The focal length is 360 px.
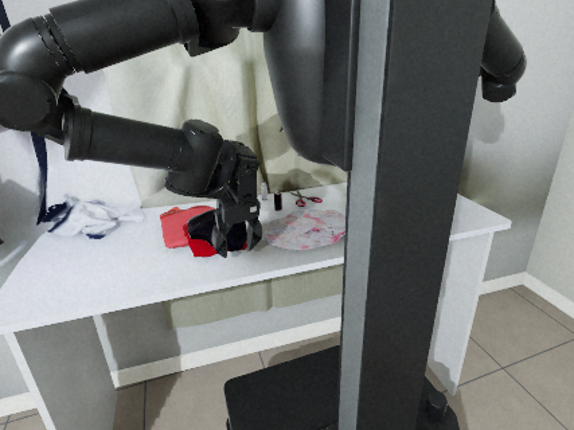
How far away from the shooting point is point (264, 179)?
1.22 meters

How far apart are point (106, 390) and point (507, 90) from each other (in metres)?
1.53

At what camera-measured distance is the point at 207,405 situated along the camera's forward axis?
1.37 m

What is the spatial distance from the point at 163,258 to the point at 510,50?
0.91m

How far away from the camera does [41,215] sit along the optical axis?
1.09 metres

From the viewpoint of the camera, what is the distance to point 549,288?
1759 mm

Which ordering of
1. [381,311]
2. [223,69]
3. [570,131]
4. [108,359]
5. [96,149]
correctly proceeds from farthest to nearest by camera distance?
[570,131] → [108,359] → [223,69] → [381,311] → [96,149]

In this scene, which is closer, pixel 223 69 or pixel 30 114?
pixel 30 114

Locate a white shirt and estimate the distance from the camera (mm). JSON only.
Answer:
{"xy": [102, 215], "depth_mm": 1036}

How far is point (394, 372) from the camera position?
2.210ft

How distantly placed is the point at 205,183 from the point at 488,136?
1.28 m

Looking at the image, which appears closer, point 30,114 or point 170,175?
point 30,114

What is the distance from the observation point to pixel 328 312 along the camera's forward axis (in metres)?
1.61

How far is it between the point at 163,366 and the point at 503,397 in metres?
1.30

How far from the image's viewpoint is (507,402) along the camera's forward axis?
4.337ft

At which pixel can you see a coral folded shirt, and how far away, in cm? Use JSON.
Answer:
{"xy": [176, 230], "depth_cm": 96.4}

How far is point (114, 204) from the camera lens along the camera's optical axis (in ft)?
3.79

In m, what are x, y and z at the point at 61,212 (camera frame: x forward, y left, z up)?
(1.059, 0.641, 0.011)

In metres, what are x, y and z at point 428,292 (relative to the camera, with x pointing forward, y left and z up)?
(0.608, -0.241, -0.129)
